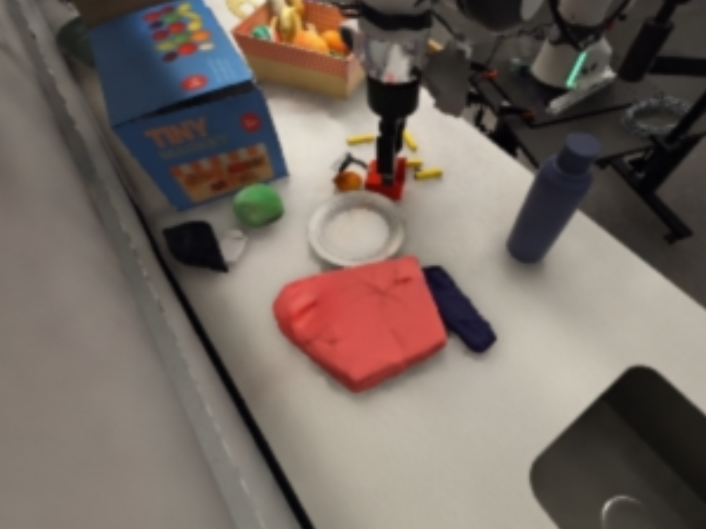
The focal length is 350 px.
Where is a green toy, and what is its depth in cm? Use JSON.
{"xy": [248, 205], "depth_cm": 54.5}
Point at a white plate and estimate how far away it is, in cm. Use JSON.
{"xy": [337, 224], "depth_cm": 58.7}
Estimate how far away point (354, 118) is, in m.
0.733
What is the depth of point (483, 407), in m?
0.451
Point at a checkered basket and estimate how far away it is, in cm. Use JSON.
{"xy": [292, 67], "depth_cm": 72.5}
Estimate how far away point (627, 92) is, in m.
1.018
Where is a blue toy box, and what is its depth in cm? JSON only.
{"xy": [163, 106], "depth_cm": 45.9}
